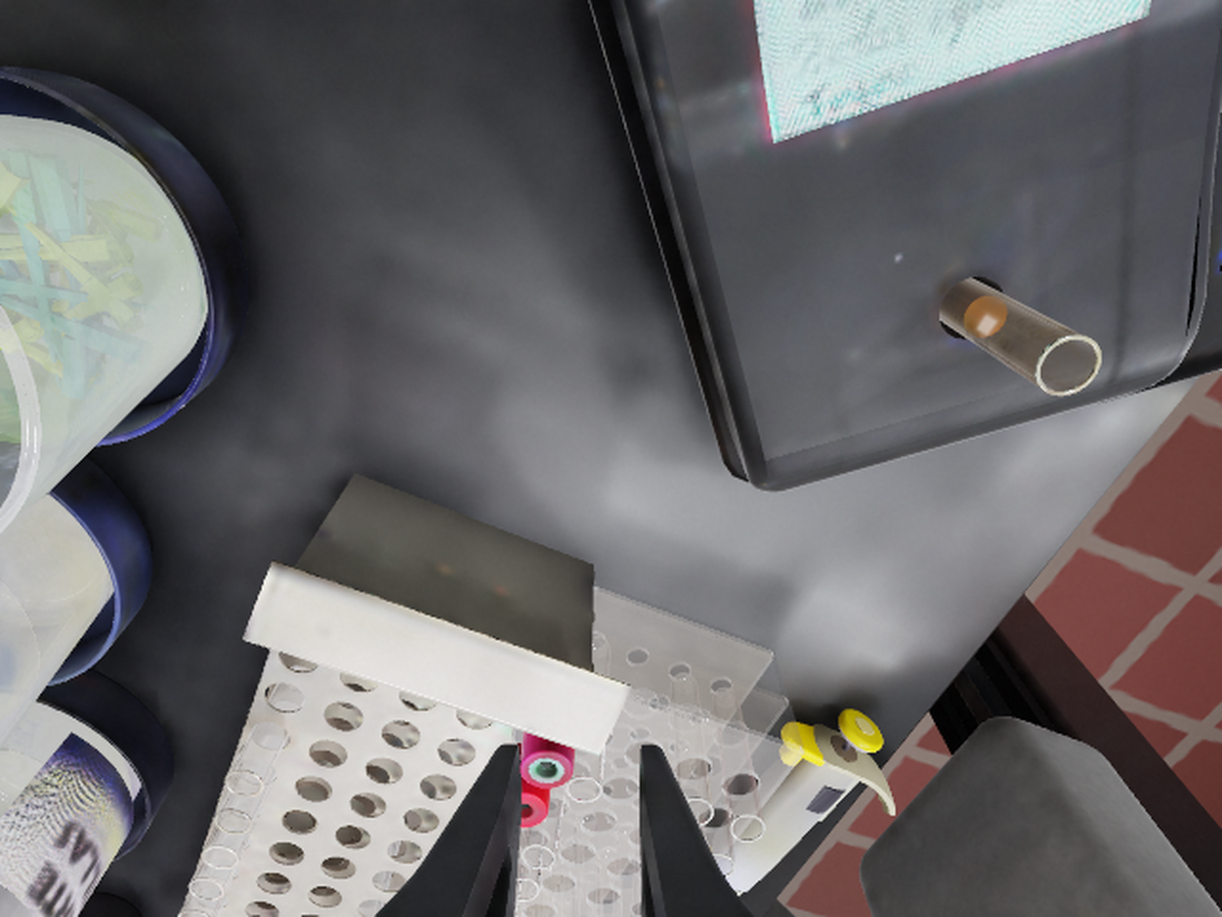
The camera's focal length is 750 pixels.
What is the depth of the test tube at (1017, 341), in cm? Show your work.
Physical size ≈ 1.2 cm
Opposite edges: (1006, 364), (1034, 309)
Size in the image = √((1034 − 1006)² + (364 − 309)²) = 62 px
Distance from the camera = focal length × physical size ÷ size in the image = 750 × 1.2 ÷ 62 = 14.5 cm
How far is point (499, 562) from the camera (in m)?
0.264
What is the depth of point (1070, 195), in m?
0.159
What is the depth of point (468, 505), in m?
0.278
